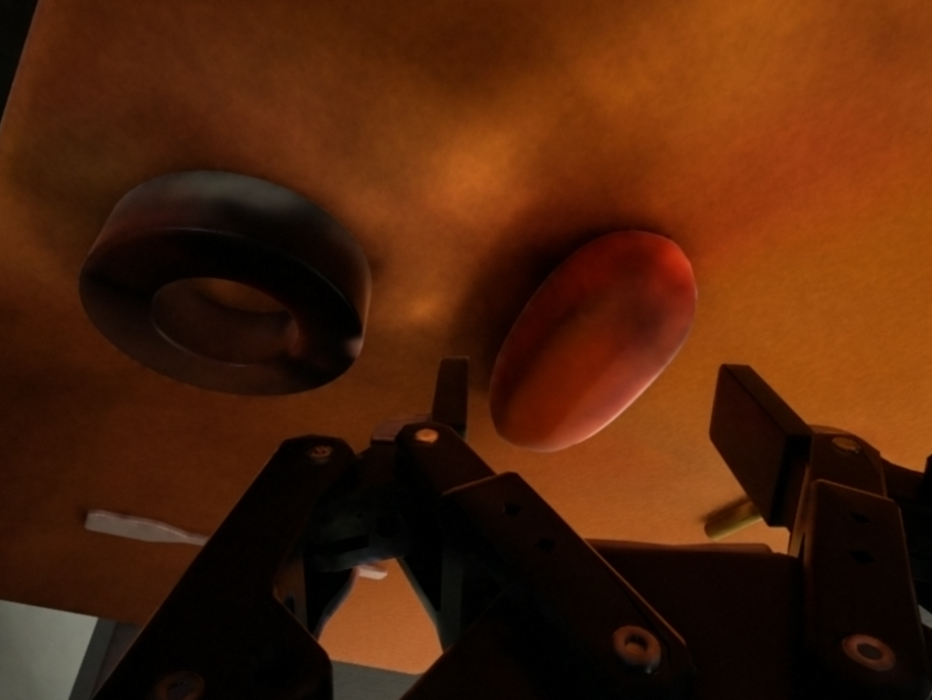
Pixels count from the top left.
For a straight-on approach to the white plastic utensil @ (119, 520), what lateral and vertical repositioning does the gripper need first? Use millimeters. left by 191 and down by 114
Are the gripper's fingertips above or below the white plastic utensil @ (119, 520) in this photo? above
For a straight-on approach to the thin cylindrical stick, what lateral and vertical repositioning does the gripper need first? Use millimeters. right by 80 and down by 103
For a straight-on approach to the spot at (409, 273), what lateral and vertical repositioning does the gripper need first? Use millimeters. left by 47 and up by 28
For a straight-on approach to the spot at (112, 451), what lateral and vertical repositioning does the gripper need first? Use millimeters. left by 169 and down by 60
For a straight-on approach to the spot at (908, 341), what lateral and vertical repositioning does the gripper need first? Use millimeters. right by 96 and up by 5
